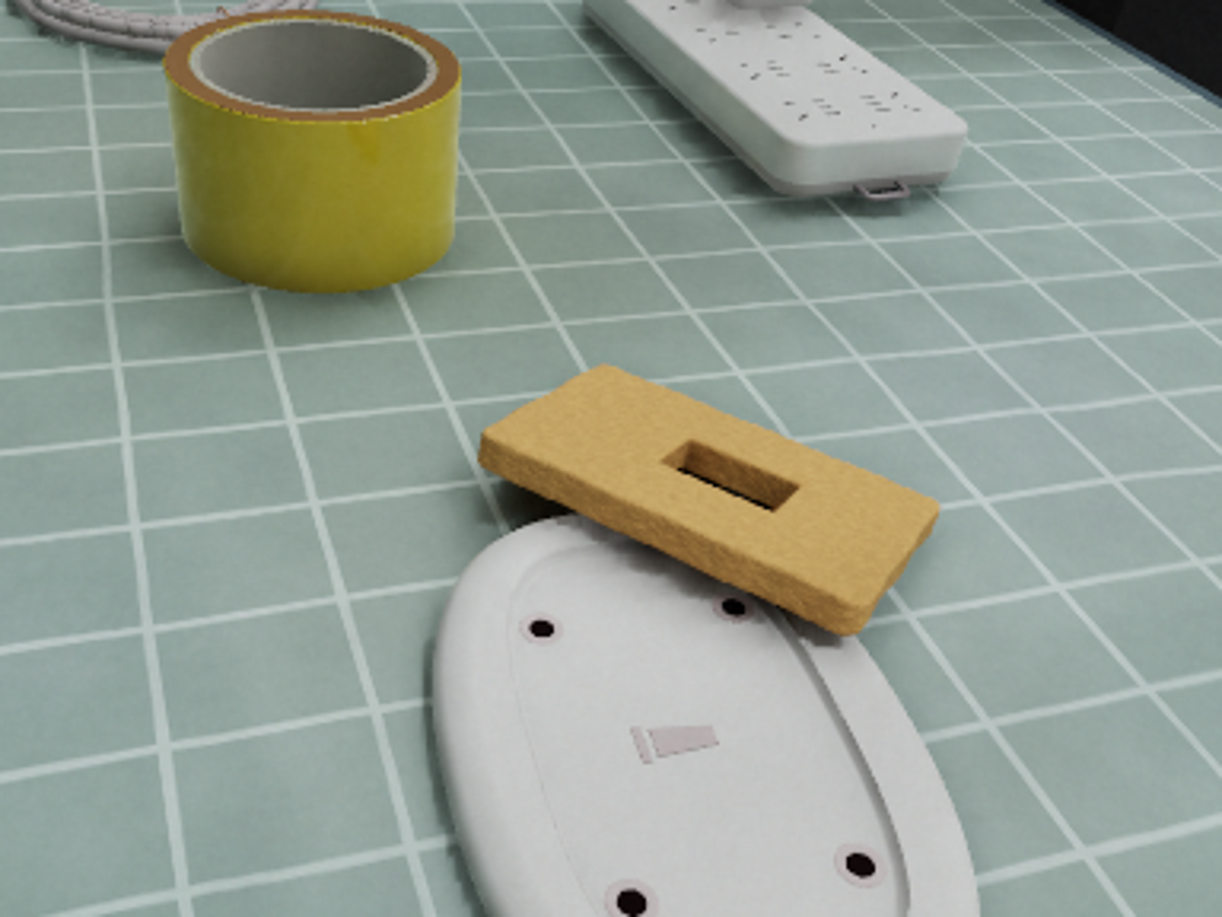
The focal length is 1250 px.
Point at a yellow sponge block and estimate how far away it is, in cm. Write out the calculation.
Location: (806, 558)
Opposite edges: (522, 407), (900, 573)
Apparent size = √((900 - 522)² + (573 - 407)²) = 413 px
Real size ≈ 11.2 cm
Depth = focal length · real size / apparent size = 1250 · 11.2 / 413 = 33.9 cm
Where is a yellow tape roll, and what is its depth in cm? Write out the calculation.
Location: (303, 202)
Opposite edges: (171, 151), (457, 151)
Apparent size = 457 - 171 = 286 px
Real size ≈ 9.5 cm
Depth = focal length · real size / apparent size = 1250 · 9.5 / 286 = 41.5 cm
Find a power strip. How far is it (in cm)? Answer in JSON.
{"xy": [816, 141], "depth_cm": 49.5}
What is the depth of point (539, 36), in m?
0.632
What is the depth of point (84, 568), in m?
0.320
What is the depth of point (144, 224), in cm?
45.5
